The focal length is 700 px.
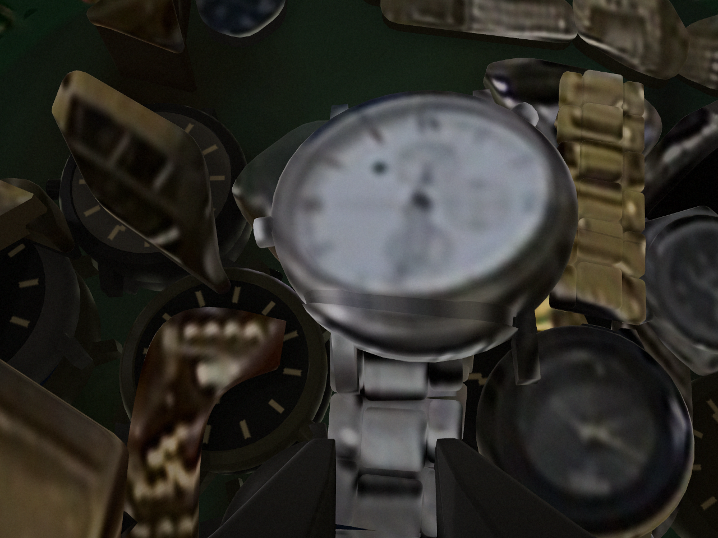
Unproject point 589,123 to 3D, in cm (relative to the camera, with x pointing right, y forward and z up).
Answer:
(4.2, 12.7, 2.6)

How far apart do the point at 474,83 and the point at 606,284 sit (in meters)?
0.065

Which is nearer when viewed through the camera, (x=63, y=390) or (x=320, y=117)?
(x=63, y=390)

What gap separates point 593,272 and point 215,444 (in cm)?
6.7

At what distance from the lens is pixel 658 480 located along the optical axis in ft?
0.328

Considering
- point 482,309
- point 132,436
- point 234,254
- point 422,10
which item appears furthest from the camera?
point 422,10

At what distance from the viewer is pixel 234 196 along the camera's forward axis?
12.0cm

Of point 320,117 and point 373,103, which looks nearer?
point 373,103

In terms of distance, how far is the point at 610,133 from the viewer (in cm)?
12.6

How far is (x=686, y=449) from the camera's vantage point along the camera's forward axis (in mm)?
101

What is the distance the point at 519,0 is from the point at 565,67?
0.024m

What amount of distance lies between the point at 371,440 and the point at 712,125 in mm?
107

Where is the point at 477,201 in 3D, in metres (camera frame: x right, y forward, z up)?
(0.015, 0.088, 0.009)

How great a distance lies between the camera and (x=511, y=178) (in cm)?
8.9

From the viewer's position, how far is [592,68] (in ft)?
0.527

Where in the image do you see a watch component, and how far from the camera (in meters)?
(156, 189), 0.117 meters

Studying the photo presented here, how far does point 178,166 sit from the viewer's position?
11.9cm

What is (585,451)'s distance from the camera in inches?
3.97

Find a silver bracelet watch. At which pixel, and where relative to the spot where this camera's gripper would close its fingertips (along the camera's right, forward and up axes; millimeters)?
(436, 251), offset (6, -1, 28)
